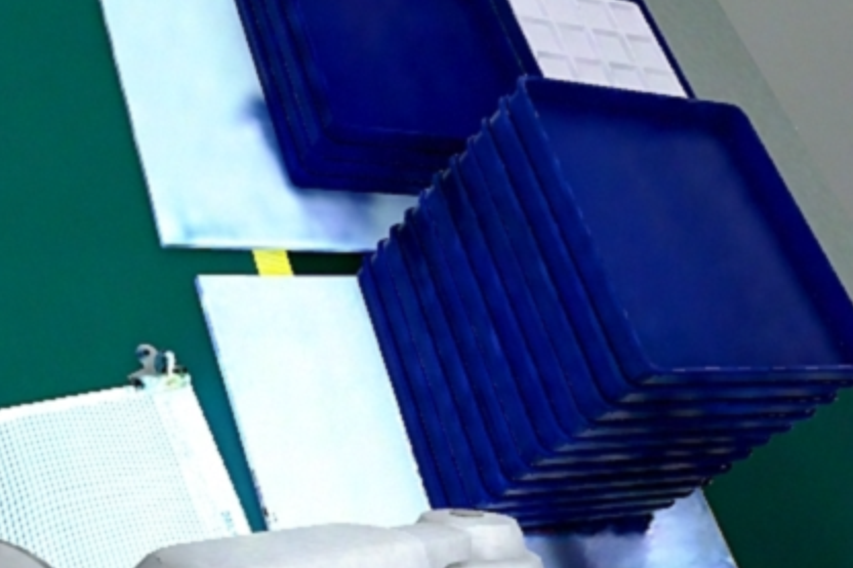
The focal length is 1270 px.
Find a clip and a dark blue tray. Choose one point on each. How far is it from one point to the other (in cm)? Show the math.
Clip: at (142, 380), depth ≈ 109.8 cm
Dark blue tray: at (655, 292), depth ≈ 104.3 cm
Difference in the image plane ≈ 43.7 cm
Depth difference = 109.8 - 104.3 = 5.5 cm
Straight-line distance = √(difference in the image plane² + depth difference²) = √(43.7² + 5.5²) = 44.0 cm
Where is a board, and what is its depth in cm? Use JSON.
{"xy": [187, 111], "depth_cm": 133.2}
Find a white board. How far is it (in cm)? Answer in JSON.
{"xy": [322, 331], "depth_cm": 123.2}
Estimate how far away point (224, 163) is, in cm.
131.1
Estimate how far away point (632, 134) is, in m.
1.171
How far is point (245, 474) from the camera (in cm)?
110.2
